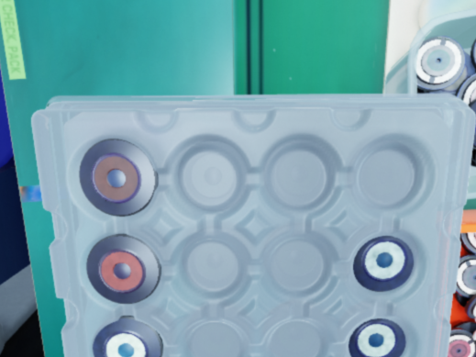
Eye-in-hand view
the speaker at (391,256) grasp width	4.3 cm
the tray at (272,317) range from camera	16.3 cm
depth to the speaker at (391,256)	16.4 cm
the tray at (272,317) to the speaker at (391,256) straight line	9.4 cm
